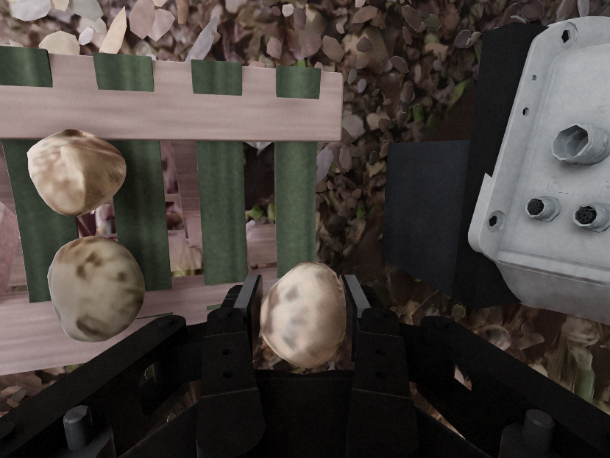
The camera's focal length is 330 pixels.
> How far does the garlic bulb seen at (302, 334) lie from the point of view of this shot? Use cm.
about 13 centimetres
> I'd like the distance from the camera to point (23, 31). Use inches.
about 11 inches
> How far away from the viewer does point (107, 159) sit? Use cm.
about 15 centimetres
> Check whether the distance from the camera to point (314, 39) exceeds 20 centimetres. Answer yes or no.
yes
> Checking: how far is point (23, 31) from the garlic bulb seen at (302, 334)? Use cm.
about 35 centimetres
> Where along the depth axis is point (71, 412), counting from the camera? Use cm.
about 7 centimetres
